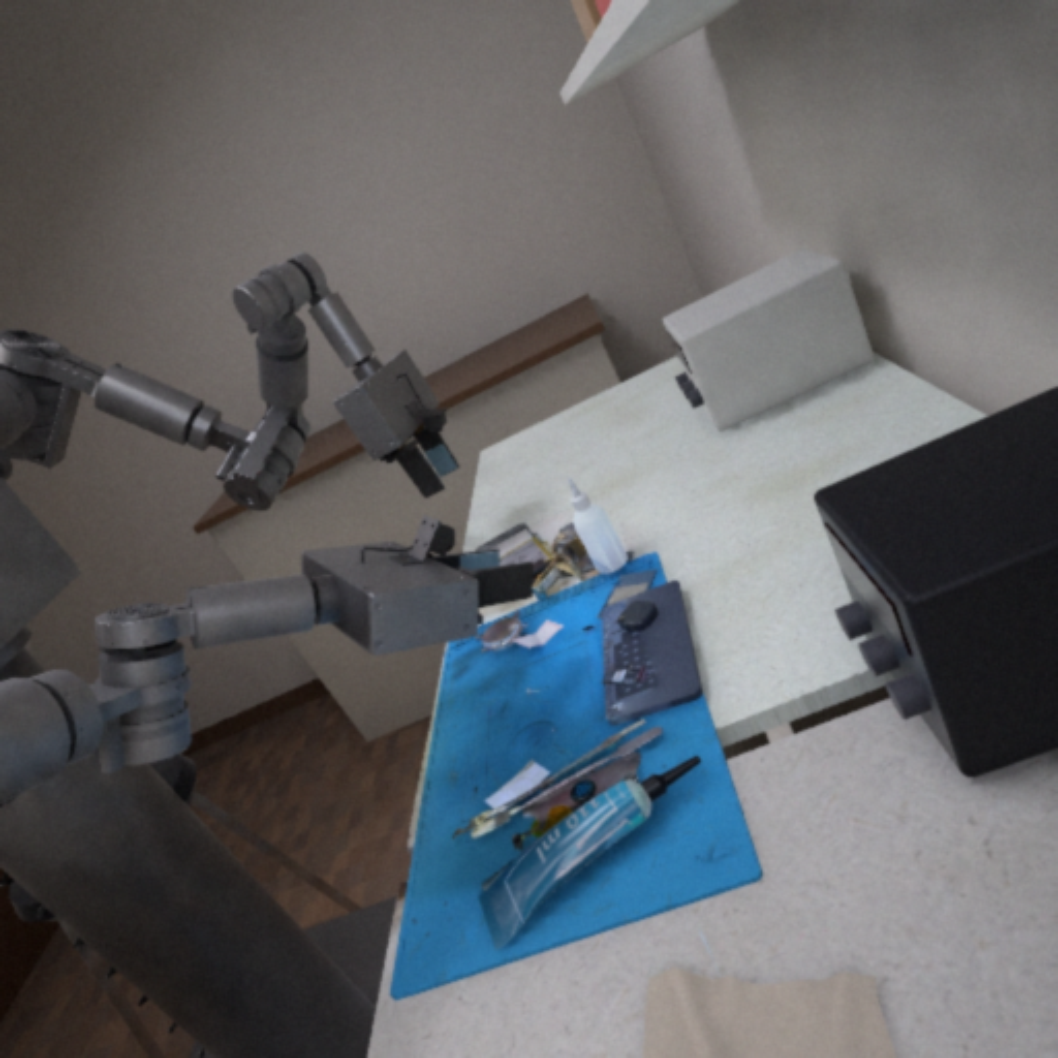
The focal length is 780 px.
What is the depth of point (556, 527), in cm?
96.3
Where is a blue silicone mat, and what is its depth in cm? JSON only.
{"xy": [685, 823], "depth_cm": 49.2}
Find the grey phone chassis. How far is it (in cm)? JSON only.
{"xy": [666, 668], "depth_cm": 61.8}
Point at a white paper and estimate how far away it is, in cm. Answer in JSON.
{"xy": [534, 775], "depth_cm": 59.2}
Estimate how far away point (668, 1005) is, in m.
0.399
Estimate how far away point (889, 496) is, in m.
0.456
